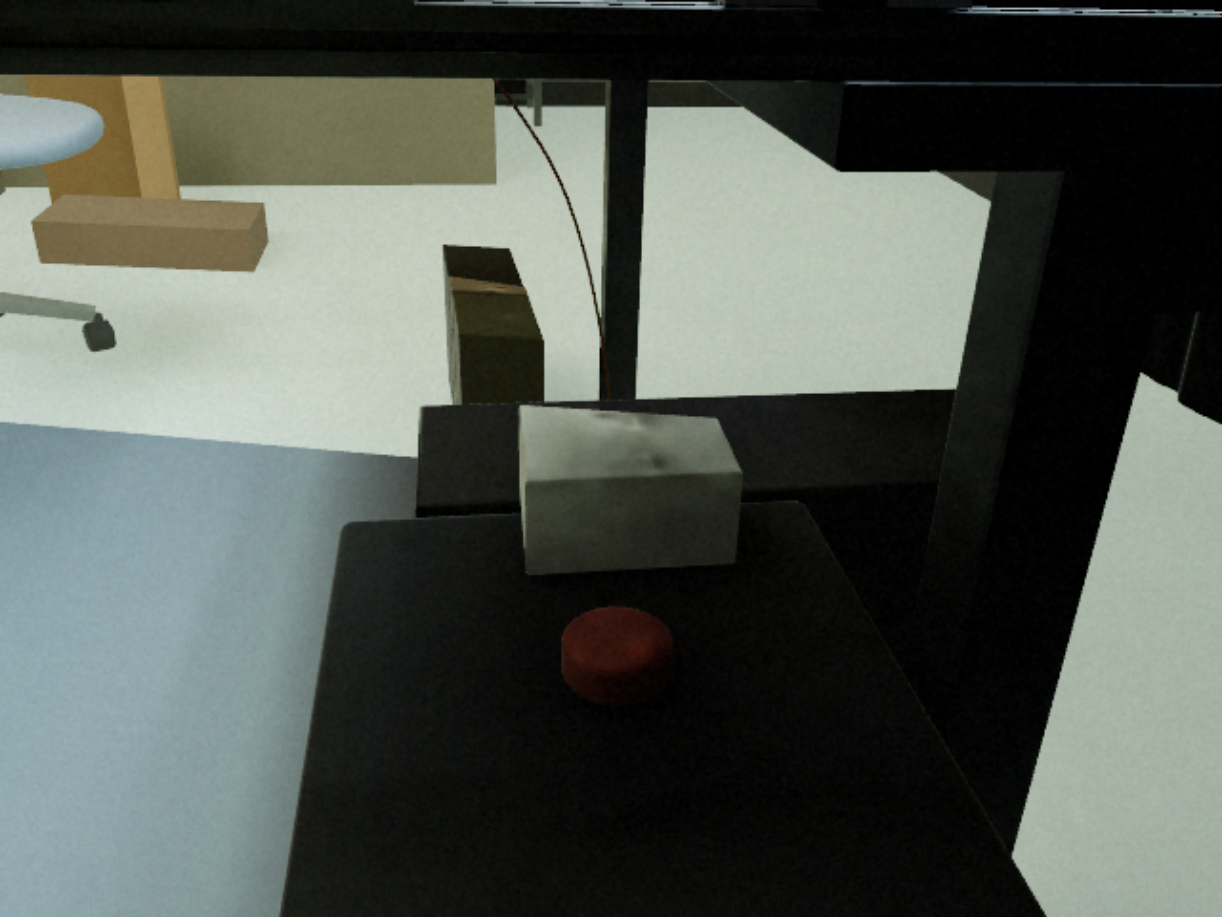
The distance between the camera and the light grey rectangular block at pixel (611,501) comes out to 53 centimetres.
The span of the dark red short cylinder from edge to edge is 5 centimetres.
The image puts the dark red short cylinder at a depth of 45 centimetres.
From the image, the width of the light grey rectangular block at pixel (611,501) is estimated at 11 centimetres.
